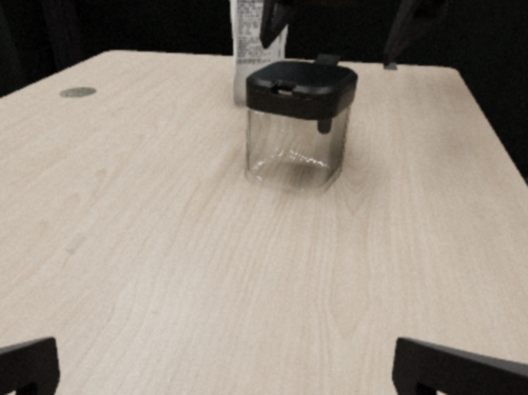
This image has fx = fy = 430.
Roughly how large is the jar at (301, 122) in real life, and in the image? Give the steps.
Physical size: about 10.8 cm
Endpoints: (301, 61), (301, 198)
Size in the image = 198 - 61 = 137 px
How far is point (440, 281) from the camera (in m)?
0.26
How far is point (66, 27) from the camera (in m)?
1.47
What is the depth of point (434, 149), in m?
0.42
